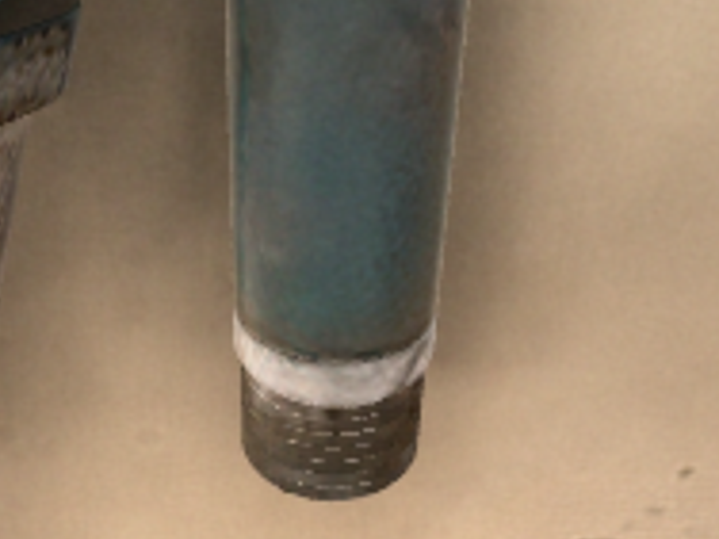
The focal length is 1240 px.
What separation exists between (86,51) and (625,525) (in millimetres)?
94

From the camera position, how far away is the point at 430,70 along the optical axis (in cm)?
10.5

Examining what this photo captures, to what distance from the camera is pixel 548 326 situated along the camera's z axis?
5.71 inches

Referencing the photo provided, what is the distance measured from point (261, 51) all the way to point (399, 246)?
22mm

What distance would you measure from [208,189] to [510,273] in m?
0.04

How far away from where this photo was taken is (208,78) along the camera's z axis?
125 mm

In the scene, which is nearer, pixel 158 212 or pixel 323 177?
pixel 323 177

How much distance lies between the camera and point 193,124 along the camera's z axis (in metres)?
0.13

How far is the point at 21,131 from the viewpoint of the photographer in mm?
104

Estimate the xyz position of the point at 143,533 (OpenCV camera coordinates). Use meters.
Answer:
(-0.029, 0.036, 0.165)

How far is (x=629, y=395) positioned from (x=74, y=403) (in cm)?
6.8

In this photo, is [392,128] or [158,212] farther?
[158,212]

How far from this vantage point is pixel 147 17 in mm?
121

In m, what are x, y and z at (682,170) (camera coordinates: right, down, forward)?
(0.034, -0.010, 0.133)

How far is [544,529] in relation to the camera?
0.17 meters

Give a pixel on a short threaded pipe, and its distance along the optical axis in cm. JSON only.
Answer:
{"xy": [365, 185], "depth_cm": 10.9}

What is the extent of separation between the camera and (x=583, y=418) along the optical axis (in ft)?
0.50
